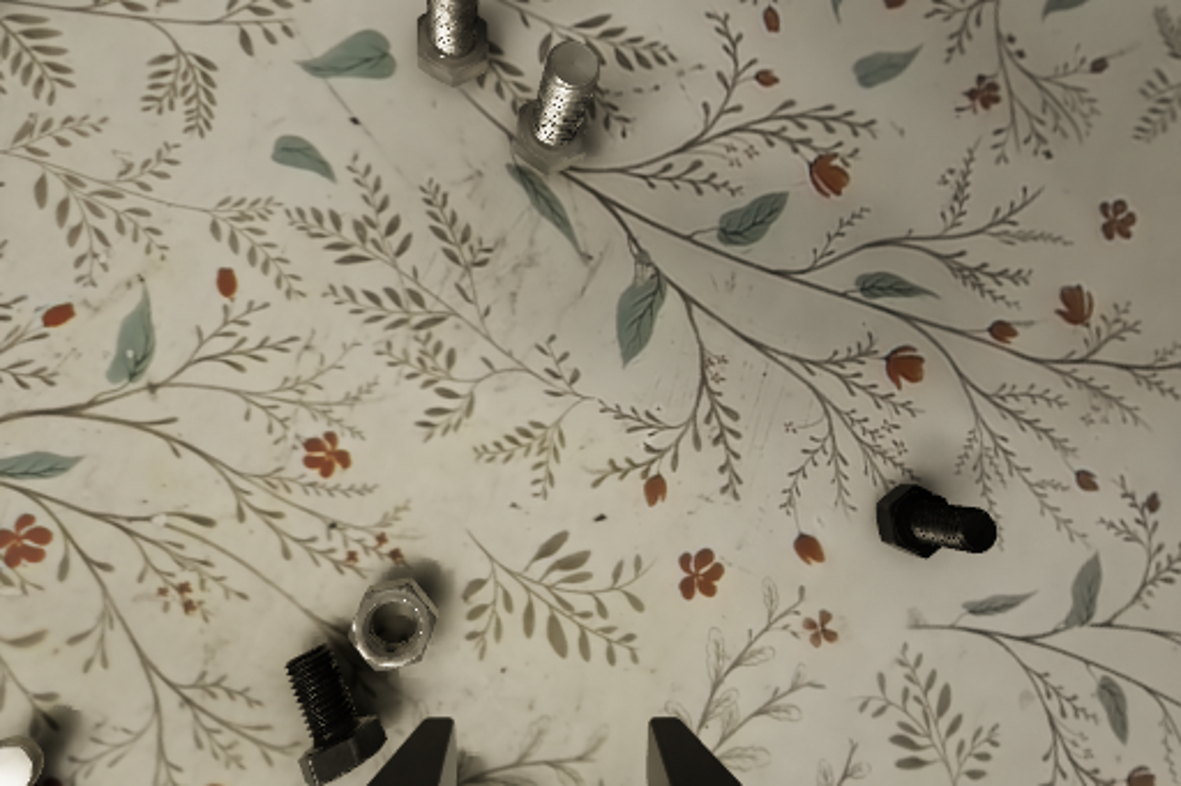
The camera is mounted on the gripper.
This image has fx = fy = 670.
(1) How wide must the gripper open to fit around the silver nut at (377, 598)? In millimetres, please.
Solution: Close to 22 millimeters.
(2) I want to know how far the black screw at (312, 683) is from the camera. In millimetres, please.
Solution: Its depth is about 192 millimeters.
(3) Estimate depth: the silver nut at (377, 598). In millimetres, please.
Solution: The silver nut at (377, 598) sits about 199 millimeters away.
